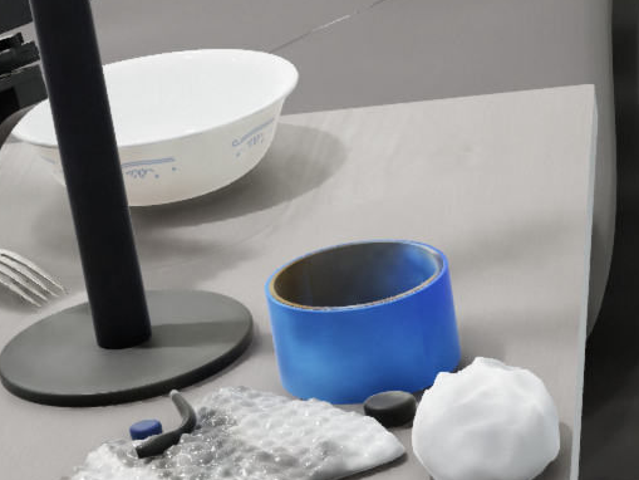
If I drew a straight line from the white lumpy ball seen at (456, 442) to the black curved rod seen at (158, 444), how long would it be?
a) 0.4 ft b) 0.8 ft c) 0.2 ft d) 1.5 ft

a

Of the white lumpy ball seen at (456, 442) and the point at (303, 49), which lies nearer to the camera?
a) the white lumpy ball seen at (456, 442) b) the point at (303, 49)

a

How far is the black curved rod seen at (158, 444) from me, looking through this camera?
a) 3.6 ft b) 6.5 ft

a

Looking at this photo, what's the depth of the point at (209, 165)?
a) 4.5 ft b) 7.6 ft

a

what's the real distance the point at (118, 338) to the point at (598, 401)
a) 7.6 ft b) 3.7 ft c) 2.6 ft d) 5.3 ft

b

How far away from the viewer does the point at (501, 289) sit?
a) 6.5 ft b) 4.0 ft c) 2.5 ft d) 1.5 ft

b

